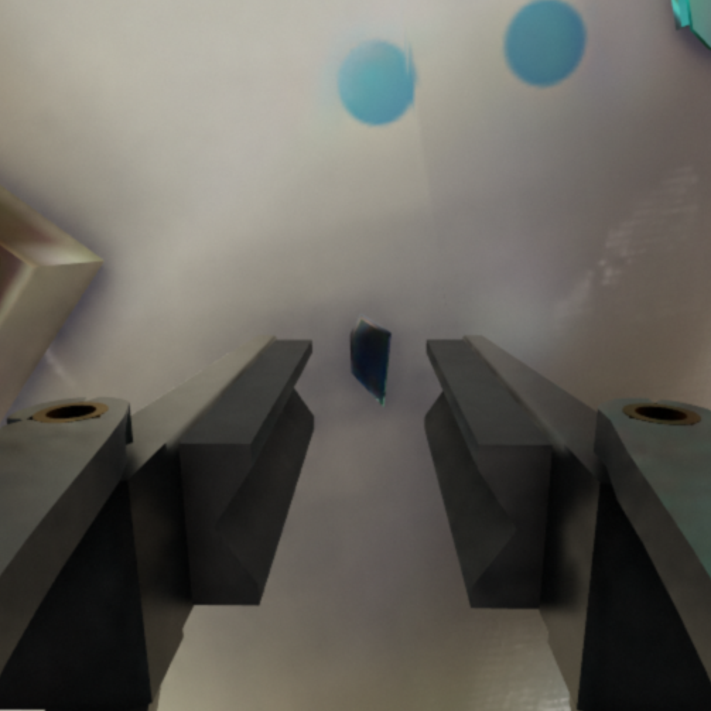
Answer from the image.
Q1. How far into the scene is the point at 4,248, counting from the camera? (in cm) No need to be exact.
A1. 11cm

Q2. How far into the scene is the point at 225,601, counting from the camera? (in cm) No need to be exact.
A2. 6cm

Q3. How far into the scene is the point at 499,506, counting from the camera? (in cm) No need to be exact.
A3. 7cm

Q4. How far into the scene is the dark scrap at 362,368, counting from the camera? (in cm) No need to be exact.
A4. 13cm

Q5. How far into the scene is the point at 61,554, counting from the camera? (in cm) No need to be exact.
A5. 3cm

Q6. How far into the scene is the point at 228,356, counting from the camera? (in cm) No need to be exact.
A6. 10cm

